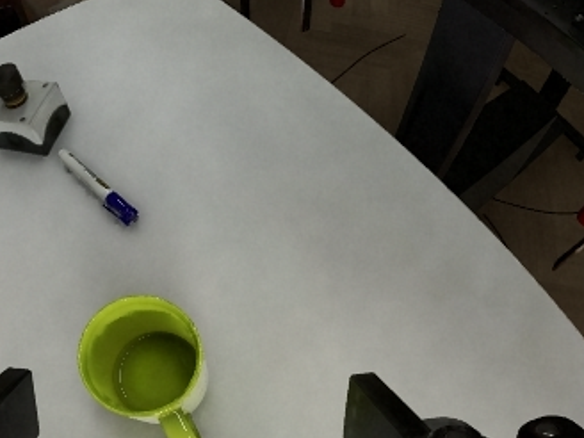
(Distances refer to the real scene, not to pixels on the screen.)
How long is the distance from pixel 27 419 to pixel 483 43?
546 mm

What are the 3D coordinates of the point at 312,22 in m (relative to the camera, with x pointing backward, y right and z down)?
(-1.812, 0.119, -0.878)

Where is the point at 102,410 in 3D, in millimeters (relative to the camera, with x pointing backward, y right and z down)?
(-320, -153, 169)

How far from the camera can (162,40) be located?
567mm

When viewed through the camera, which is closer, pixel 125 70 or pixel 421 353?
pixel 421 353

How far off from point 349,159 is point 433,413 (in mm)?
284

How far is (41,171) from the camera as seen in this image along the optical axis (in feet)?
1.412

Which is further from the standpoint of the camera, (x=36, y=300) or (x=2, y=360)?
(x=36, y=300)

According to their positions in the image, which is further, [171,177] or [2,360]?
[171,177]

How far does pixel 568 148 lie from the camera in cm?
158.6

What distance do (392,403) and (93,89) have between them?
540mm

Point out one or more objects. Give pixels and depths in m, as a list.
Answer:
- emergency stop button box (29, 118): 0.397 m
- yellow green cup (157, 385): 0.333 m

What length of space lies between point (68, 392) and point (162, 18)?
544 millimetres

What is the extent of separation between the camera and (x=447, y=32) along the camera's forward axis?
494 millimetres

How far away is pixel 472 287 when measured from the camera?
16.61 inches

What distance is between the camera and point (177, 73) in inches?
20.93

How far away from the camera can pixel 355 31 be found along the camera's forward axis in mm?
1807

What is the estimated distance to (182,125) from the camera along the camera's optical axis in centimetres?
48.6
